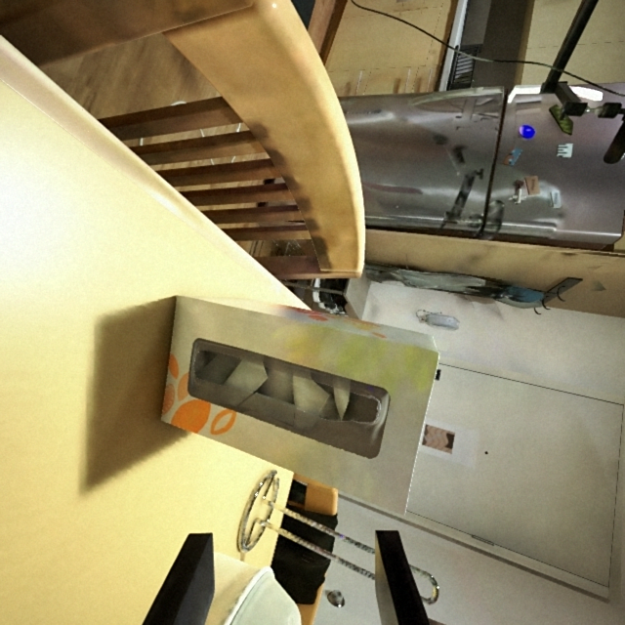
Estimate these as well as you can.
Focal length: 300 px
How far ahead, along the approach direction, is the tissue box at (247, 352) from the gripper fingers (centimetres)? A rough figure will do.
Approximately 16 cm.
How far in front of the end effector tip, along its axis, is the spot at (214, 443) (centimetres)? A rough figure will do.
Approximately 28 cm.
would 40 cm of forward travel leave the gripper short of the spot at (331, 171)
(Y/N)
N.
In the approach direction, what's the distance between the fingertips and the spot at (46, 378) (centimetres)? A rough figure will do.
Approximately 9 cm.
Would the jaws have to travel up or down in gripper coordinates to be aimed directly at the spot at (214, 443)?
Down.
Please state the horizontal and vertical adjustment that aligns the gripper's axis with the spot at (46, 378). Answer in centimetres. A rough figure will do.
Left by 16 cm and up by 3 cm.
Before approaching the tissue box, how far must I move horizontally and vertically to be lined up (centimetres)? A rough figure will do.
Left by 5 cm and up by 3 cm.
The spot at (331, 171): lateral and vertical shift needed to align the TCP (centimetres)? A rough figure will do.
Right by 3 cm and up by 22 cm.
